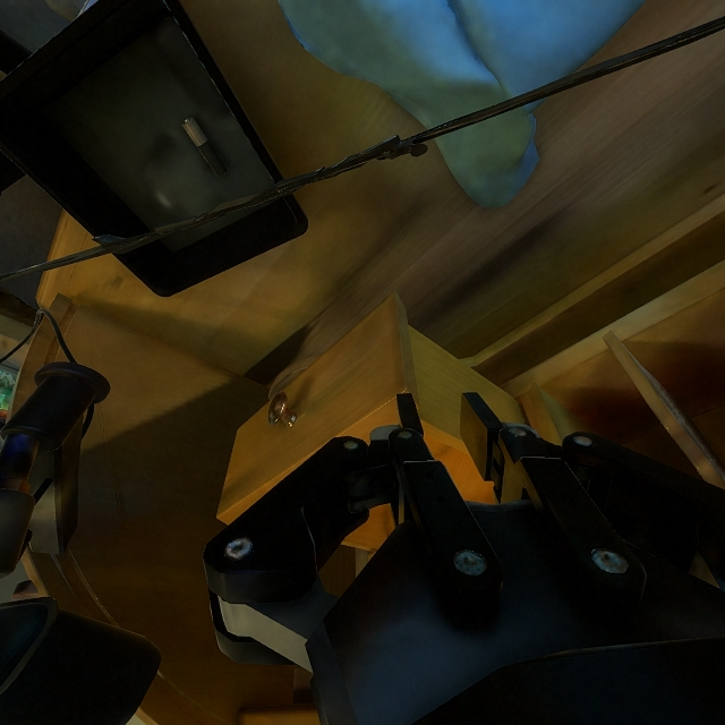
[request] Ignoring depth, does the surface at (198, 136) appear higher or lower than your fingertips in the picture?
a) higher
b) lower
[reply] a)
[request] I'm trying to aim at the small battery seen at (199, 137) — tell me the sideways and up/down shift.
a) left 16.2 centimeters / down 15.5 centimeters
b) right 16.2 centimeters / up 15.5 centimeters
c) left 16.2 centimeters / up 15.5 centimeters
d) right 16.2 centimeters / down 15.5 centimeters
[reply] c)
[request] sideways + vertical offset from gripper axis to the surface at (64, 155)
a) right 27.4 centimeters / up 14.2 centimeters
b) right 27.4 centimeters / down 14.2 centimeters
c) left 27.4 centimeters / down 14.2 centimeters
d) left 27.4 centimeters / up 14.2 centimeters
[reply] d)
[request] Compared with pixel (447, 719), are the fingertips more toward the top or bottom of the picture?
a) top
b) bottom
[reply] a)
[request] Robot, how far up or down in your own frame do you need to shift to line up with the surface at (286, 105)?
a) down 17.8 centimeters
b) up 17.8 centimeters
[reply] b)
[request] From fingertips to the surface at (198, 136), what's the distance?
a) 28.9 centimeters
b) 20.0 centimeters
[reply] a)
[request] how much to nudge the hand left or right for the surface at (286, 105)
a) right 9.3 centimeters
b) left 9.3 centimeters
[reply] b)
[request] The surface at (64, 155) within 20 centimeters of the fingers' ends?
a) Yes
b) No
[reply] b)
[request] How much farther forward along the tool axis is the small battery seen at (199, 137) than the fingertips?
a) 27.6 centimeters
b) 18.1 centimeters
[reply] b)
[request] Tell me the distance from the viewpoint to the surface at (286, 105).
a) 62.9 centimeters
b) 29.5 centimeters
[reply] b)
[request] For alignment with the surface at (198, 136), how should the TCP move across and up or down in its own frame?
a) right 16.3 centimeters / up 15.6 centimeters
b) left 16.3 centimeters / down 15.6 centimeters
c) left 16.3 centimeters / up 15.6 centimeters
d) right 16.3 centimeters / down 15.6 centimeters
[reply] c)
